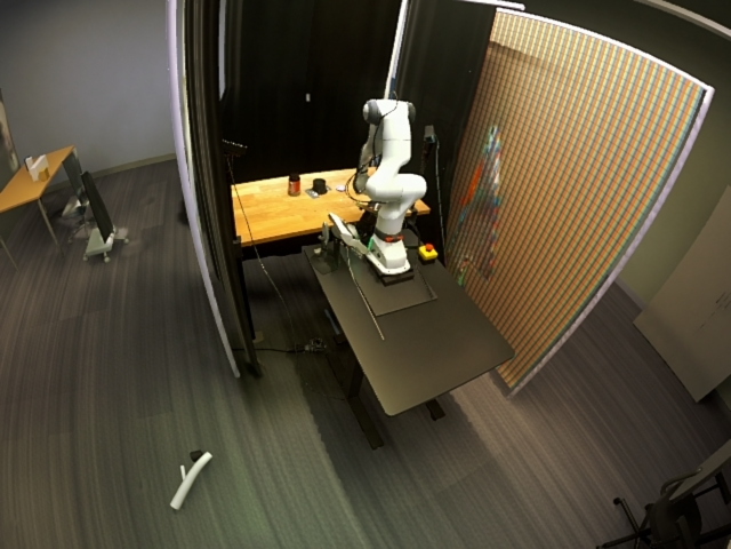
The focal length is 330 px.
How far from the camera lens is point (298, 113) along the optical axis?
1956 mm

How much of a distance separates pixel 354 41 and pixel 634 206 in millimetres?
1874

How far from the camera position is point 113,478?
3.998ft

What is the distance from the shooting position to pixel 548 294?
1528 millimetres

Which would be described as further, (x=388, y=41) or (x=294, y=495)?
(x=388, y=41)

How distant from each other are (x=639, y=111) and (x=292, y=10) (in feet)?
6.033

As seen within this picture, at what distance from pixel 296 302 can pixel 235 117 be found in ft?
4.500

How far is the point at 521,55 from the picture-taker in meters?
1.266

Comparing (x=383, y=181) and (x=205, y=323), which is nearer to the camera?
(x=383, y=181)

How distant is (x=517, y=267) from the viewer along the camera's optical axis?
5.549 ft

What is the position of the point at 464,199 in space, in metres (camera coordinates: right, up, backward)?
(0.618, 0.468, -1.964)

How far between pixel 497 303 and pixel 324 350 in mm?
1147

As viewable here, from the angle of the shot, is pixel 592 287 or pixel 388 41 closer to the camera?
pixel 592 287

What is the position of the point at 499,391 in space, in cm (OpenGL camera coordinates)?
(92.5, -80.7, -204.7)

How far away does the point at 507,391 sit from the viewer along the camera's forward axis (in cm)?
205.1

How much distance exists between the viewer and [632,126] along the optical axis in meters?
0.912

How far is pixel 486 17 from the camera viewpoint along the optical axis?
117.6cm
